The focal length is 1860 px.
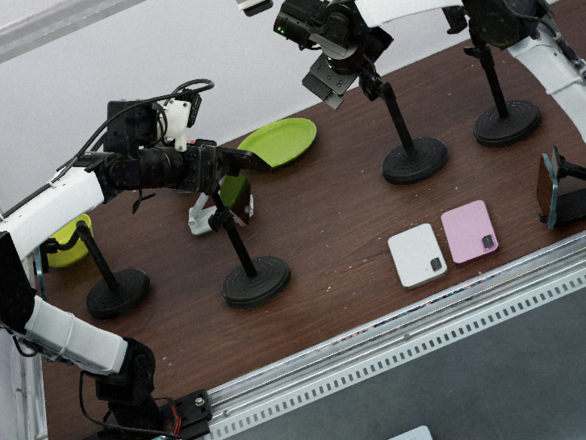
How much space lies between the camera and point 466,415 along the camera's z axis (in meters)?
2.449

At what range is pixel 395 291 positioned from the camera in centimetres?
274.8

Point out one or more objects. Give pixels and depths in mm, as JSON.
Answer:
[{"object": "pink phone", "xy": [475, 223], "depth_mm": 2801}, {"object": "black round base stand", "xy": [415, 153], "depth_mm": 3002}, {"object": "white slab", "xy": [417, 270], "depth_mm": 2757}, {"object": "blue phone", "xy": [37, 266], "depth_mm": 2894}]

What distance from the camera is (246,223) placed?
9.901 feet

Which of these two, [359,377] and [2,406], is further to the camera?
[2,406]

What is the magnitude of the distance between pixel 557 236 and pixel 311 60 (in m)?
0.769

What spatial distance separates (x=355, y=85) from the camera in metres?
3.356

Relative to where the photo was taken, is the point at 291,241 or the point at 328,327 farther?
the point at 291,241

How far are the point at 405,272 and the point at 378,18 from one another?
39.0cm

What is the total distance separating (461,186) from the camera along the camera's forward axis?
2.914 m

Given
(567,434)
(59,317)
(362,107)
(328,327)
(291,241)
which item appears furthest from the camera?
(362,107)

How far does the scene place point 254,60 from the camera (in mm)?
3300

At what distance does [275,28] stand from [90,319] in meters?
0.598

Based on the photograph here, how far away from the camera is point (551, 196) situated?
8.732ft

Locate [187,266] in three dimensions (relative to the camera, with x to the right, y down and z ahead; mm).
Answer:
(-171, 76, 3024)

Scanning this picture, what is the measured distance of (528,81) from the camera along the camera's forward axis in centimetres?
310.2

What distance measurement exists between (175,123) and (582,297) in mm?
633

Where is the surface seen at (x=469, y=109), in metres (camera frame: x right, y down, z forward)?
(0.294, -0.184, 3.101)
